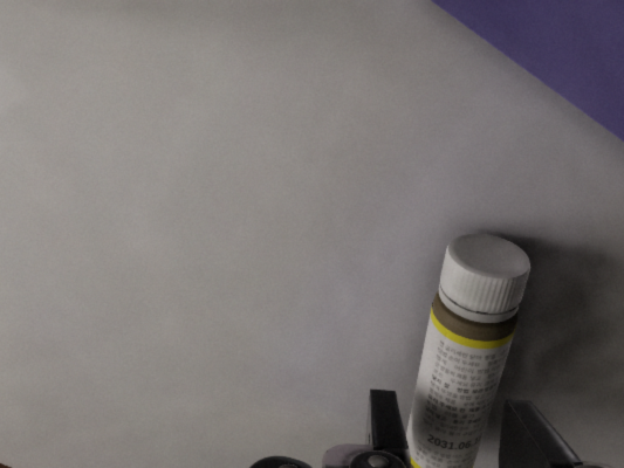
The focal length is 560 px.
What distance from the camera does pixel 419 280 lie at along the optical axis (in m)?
0.156

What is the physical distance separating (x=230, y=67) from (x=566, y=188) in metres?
0.086

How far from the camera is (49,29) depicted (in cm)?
13.0

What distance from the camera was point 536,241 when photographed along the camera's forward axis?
14.6cm

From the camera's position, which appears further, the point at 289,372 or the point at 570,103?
the point at 289,372

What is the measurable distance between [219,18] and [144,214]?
57 millimetres

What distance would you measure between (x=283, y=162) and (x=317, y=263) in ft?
0.103

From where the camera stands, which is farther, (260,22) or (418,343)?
(418,343)

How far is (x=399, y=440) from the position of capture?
0.426 feet

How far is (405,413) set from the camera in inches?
7.23

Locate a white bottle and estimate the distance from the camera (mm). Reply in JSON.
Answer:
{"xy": [443, 376], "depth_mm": 148}

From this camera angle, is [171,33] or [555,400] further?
[555,400]

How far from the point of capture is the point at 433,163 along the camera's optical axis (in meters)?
0.138

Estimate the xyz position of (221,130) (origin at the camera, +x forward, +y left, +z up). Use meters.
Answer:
(0.139, 0.022, 0.025)

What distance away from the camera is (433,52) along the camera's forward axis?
0.407ft

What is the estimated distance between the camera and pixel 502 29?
11.7cm

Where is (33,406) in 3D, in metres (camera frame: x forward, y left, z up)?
(0.198, 0.096, -0.060)
